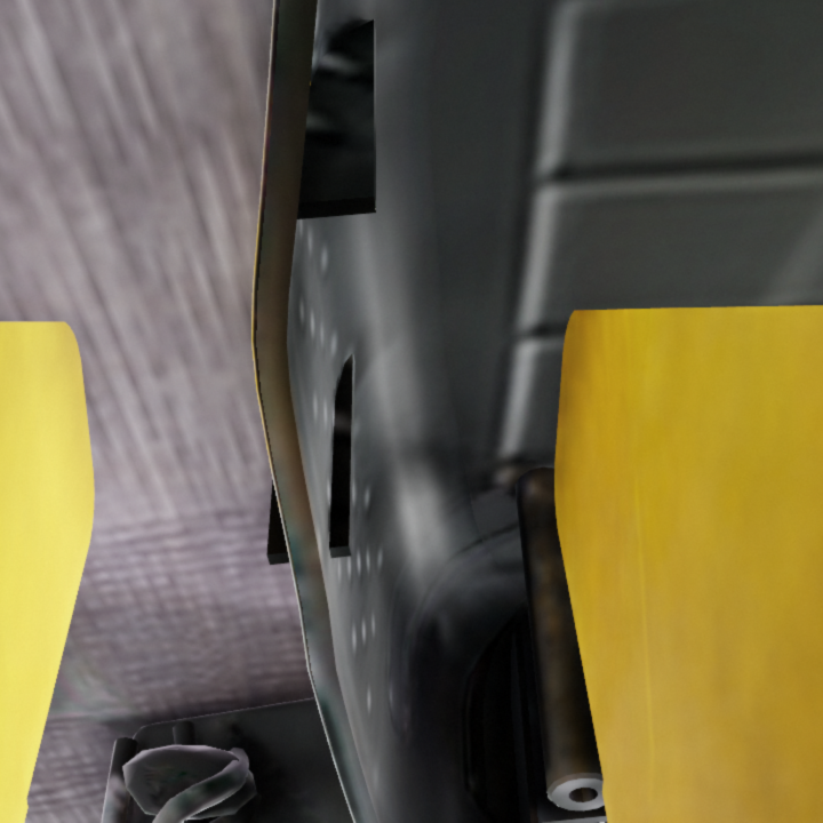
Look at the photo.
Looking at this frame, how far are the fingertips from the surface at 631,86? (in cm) 3.2 cm
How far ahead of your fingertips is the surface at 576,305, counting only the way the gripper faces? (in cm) 2.2 cm
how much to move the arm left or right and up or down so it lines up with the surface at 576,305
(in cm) Right: 1.9 cm, up: 0.0 cm
